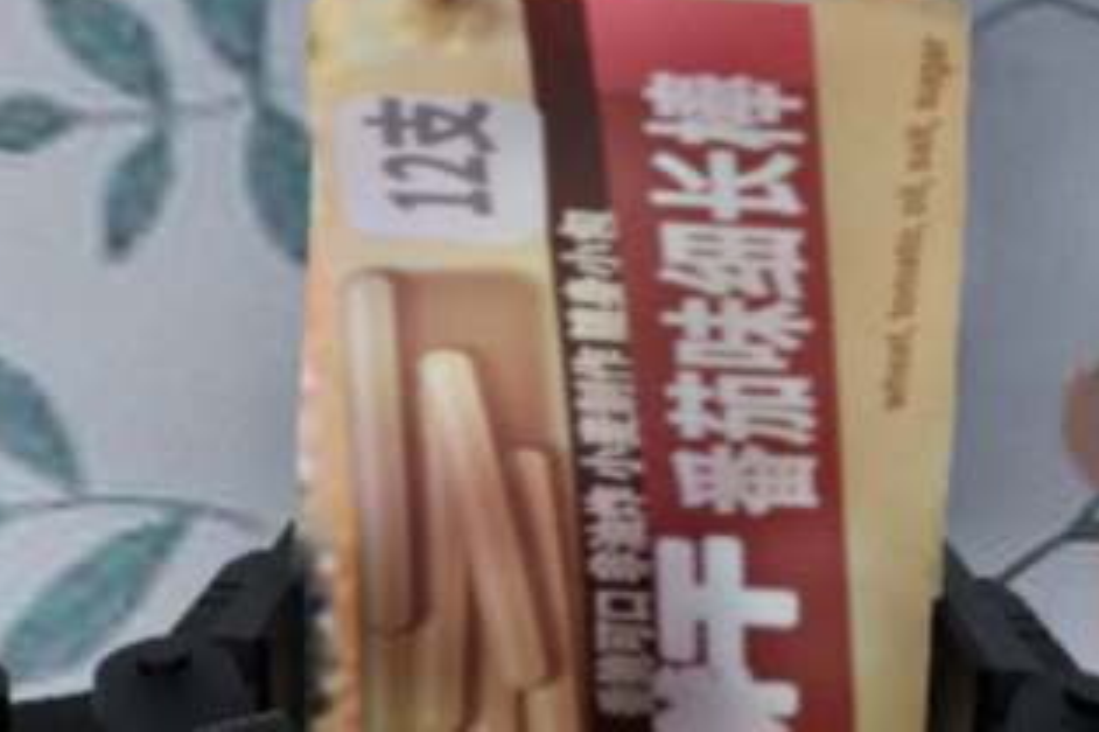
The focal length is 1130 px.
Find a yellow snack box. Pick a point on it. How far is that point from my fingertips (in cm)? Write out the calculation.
Where the fingertips would meet: at (614, 594), depth ≈ 14.8 cm
Yellow snack box: at (754, 390), depth ≈ 12.0 cm
Forward = object depth − fingertip depth = 12.0 − 14.8 = -2.8 cm
Right of the fingertips ≈ 1.4 cm
Down from the fingertips ≈ -3.1 cm
Total distance = √(forward² + right² + down²) = √((-2.8)² + 1.4² + (-3.1)²) = 4.4 cm
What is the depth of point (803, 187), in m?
0.118
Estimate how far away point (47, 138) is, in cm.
17.9
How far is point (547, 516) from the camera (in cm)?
12.2
